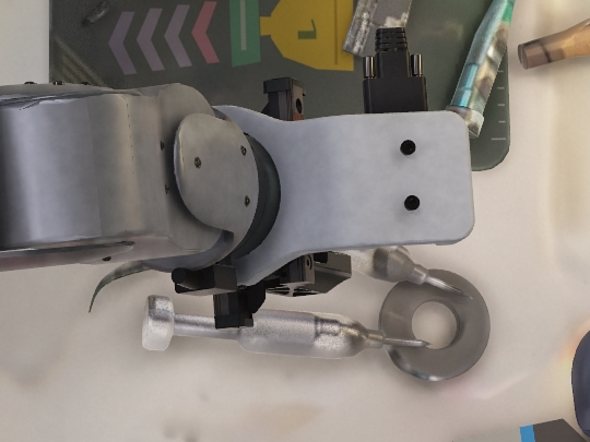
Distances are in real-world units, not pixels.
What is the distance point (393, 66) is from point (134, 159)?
0.151 m

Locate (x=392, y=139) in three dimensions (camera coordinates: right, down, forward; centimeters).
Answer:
(3.5, -2.9, 77.0)

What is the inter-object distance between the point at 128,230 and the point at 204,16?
0.318 m

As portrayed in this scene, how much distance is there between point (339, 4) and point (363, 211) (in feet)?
0.744

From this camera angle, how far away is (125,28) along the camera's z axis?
0.956m

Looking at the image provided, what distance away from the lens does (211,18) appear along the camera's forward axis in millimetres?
962

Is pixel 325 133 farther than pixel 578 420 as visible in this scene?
No

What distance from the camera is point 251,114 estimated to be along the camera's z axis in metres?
0.782

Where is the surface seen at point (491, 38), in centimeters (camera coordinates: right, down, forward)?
(8.8, -8.2, 96.3)

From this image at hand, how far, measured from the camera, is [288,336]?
929 mm

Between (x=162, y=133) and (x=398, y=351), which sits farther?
(x=398, y=351)

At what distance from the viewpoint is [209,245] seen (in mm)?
723

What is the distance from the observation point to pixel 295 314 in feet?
3.064

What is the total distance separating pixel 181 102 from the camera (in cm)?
71.5

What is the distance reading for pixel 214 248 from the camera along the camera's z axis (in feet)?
2.437

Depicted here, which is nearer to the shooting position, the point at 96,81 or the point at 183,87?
the point at 183,87

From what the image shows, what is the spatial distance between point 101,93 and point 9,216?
4.7 cm
